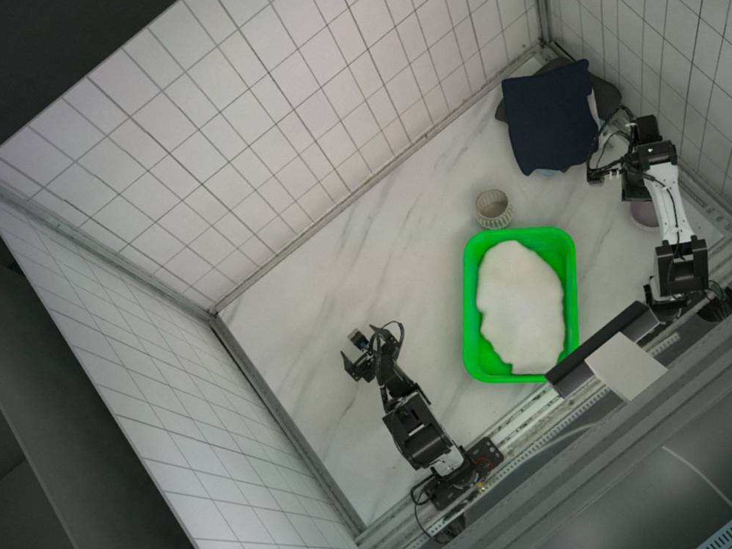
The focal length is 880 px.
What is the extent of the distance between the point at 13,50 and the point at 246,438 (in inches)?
64.53

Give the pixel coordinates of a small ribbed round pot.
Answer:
[497, 208]

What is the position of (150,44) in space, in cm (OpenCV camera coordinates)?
(-38.2, -40.8, 155.0)

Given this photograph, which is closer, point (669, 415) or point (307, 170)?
point (669, 415)

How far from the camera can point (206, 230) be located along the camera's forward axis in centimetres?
210.5

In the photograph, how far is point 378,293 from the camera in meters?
2.26

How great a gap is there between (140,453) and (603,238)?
1.31 meters

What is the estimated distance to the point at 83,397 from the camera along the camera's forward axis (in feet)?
5.46

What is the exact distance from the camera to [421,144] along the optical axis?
7.780 ft

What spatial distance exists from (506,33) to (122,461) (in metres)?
1.43

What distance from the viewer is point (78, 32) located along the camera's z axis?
2.88 meters

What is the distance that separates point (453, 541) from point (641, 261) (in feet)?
3.92

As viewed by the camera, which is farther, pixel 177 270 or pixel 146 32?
pixel 177 270

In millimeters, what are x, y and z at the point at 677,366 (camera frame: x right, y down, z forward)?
(376, 111, 1059)

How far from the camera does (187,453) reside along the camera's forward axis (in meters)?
1.47

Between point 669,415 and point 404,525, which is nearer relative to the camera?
point 669,415

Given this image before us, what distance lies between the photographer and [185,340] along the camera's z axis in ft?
6.74

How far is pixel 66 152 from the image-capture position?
63.98 inches
